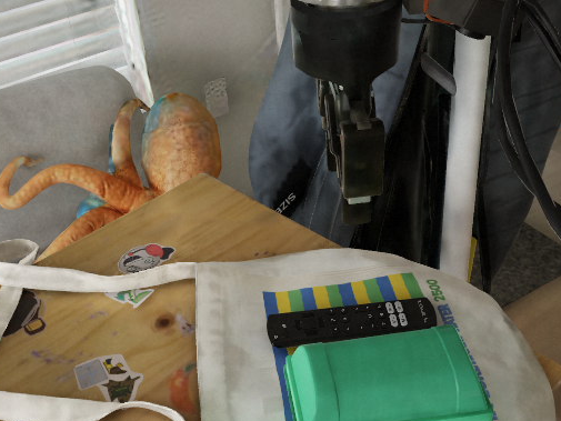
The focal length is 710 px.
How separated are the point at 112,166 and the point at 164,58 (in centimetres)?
52.1

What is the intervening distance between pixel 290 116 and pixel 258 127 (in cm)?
5.4

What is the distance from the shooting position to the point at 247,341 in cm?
66.6

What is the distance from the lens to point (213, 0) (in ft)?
6.284

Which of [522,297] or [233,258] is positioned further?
[522,297]

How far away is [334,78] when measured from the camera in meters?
0.474

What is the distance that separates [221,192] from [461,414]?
18.32 inches

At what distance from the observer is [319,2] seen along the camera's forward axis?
43.8cm

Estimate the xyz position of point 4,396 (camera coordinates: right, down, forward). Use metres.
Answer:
(-0.236, 0.159, 0.602)

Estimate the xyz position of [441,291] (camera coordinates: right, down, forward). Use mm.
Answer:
(158, 79, 697)

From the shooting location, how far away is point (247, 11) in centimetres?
199.7

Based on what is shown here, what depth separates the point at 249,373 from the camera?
0.629 meters

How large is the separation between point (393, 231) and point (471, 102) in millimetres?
195

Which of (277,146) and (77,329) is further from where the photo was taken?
(277,146)

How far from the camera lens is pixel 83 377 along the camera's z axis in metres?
0.647

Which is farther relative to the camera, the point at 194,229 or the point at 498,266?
the point at 498,266

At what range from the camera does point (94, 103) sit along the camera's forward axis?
5.314ft

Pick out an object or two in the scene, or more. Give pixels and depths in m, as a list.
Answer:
- orange plush octopus [166, 142]: 1.490 m
